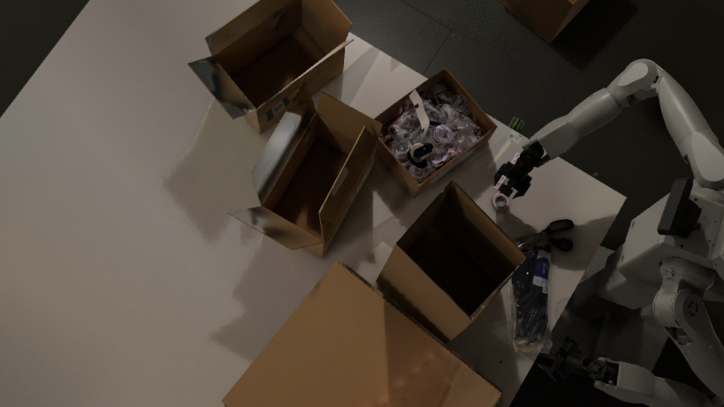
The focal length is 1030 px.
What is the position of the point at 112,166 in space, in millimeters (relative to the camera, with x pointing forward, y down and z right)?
(3620, -130, -875)

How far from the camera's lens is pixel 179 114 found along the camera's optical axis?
12.069ft

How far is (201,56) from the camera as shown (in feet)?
12.258

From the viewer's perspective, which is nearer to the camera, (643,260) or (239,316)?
(643,260)

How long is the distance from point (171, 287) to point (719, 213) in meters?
1.801

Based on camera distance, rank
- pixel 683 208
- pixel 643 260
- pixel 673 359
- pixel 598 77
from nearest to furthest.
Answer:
pixel 683 208 → pixel 643 260 → pixel 673 359 → pixel 598 77

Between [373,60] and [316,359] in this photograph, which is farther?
[373,60]

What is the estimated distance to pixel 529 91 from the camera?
15.604 feet

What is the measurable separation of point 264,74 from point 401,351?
3.723ft

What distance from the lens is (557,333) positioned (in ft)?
13.877

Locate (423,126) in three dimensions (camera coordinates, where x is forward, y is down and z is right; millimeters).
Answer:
(3568, -268, 215)

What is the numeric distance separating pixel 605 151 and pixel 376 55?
1.450 meters

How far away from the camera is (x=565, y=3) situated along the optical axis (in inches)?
175.17

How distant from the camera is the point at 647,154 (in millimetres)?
4711

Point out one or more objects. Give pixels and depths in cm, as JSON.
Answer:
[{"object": "tall brown cardboard box", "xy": [438, 265], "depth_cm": 358.8}, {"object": "brown carton", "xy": [309, 199], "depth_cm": 362.0}]

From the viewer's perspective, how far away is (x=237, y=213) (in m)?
3.277

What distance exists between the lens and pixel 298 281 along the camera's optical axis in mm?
3556

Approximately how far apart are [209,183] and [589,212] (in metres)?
1.357
